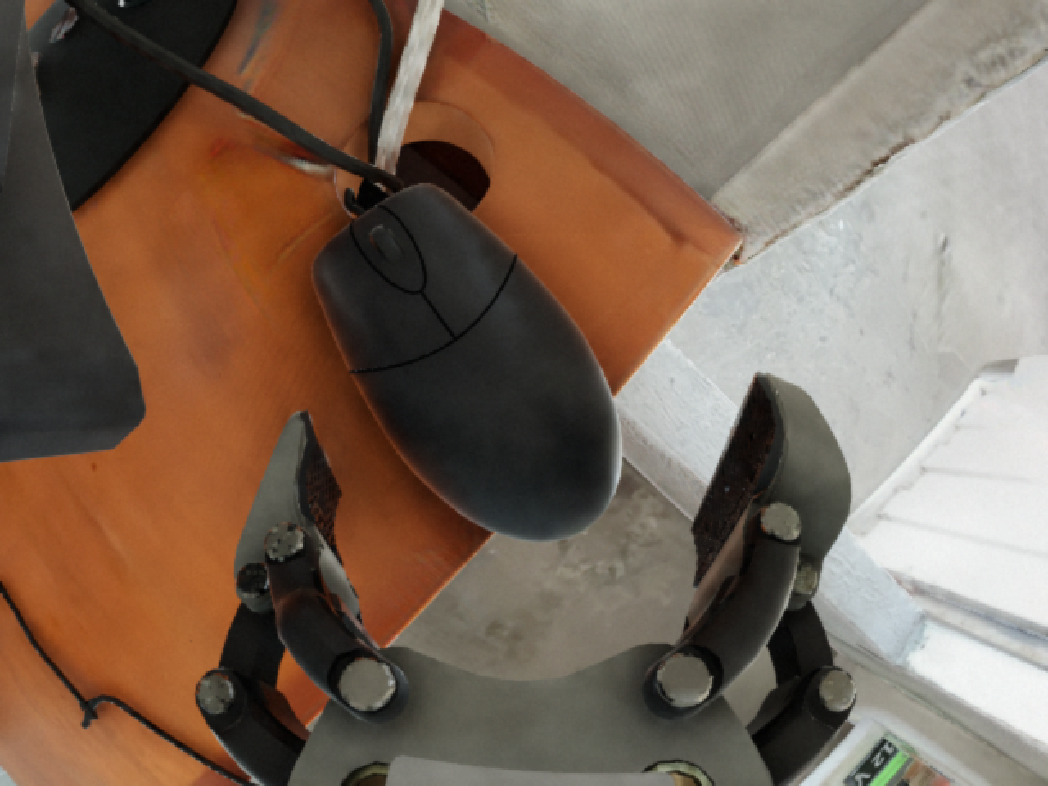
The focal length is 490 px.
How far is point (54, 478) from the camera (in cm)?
13.2
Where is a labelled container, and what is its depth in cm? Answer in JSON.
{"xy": [878, 765], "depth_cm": 63.2}
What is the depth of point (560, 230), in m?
0.151
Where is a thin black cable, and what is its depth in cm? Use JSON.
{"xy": [92, 716], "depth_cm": 11.8}
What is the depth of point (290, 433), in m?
0.107
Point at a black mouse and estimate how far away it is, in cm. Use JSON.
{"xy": [459, 359], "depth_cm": 11.1}
